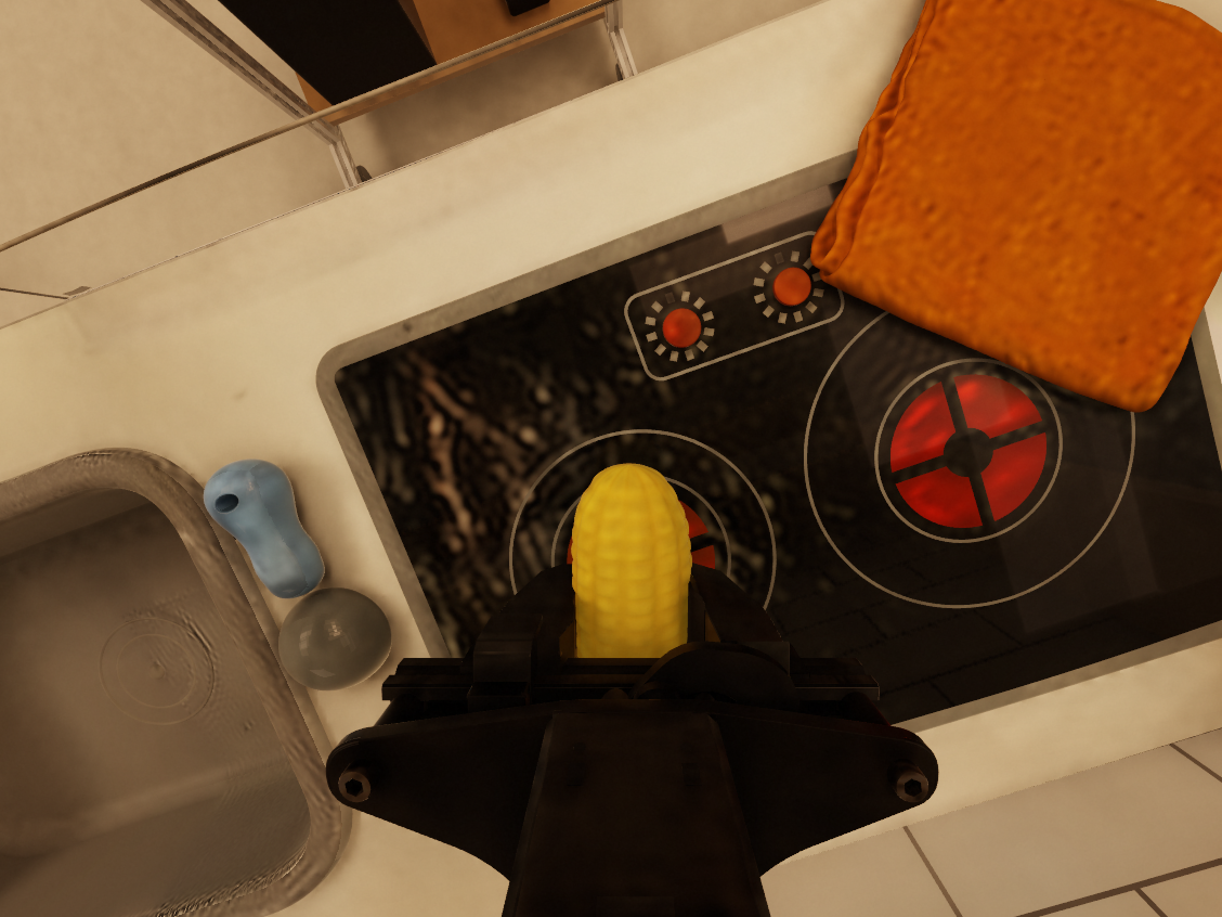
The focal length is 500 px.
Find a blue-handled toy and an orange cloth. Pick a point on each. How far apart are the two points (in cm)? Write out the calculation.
Blue-handled toy: at (355, 645), depth ≈ 16.2 cm
Orange cloth: at (1075, 267), depth ≈ 14.6 cm
Difference across the image ≈ 24.8 cm
Depth difference = 16.2 − 14.6 = 1.6 cm
Distance = √(difference across the image² + depth difference²) = √(24.8² + 1.6²) = 24.9 cm
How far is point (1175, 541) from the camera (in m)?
0.165
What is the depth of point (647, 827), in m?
0.061
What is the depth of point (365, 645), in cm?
16.4
